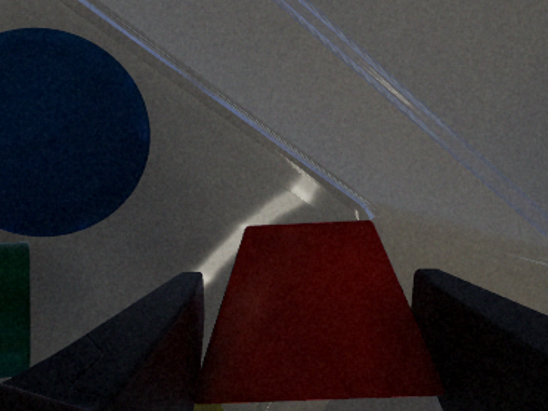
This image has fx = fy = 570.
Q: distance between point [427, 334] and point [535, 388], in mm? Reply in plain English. distance from point [427, 334] to point [535, 388] is roughly 32 millimeters
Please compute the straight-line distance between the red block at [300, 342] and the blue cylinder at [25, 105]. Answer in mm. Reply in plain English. A straight line from the red block at [300, 342] to the blue cylinder at [25, 105] would be 57 millimeters long.
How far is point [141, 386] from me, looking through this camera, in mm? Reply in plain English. Point [141, 386] lies at roughly 68 millimeters from the camera.
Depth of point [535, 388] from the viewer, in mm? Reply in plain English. In camera coordinates, point [535, 388] has a depth of 71 millimeters.
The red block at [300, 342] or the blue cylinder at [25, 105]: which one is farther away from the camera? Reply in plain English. Of the red block at [300, 342] and the blue cylinder at [25, 105], the one with the larger depth is the red block.
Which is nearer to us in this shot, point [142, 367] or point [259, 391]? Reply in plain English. Looking at point [142, 367] and point [259, 391], what sits nearer the lens is point [142, 367].
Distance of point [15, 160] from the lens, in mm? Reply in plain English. The camera sees point [15, 160] at a depth of 77 millimeters.
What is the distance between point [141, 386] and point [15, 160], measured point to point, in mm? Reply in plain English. Measured in 3D, the distance from point [141, 386] to point [15, 160] is 35 millimeters.
